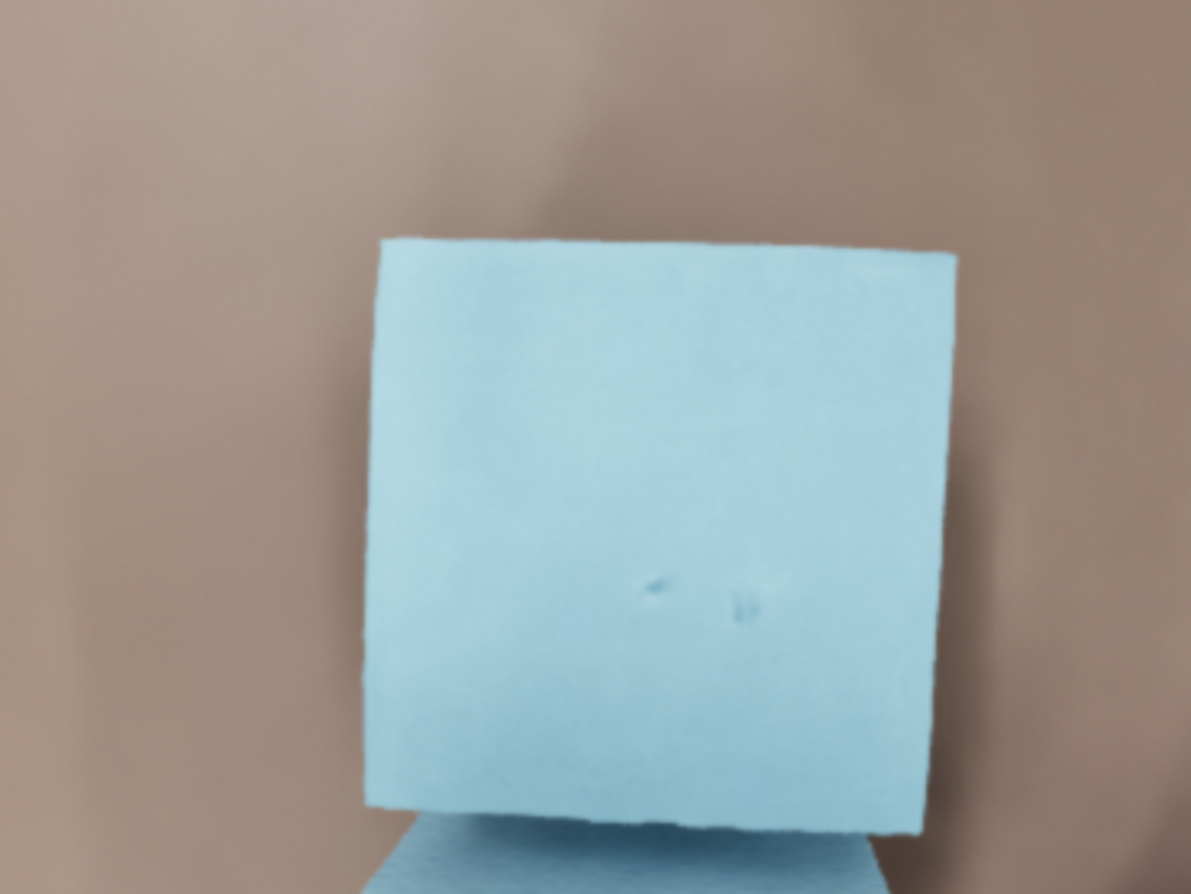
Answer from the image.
### To grasp the light blue block at column 740, row 485, what opening width is needed?
around 2.3 inches

### Report the depth value at the light blue block at column 740, row 485.
around 4.8 inches

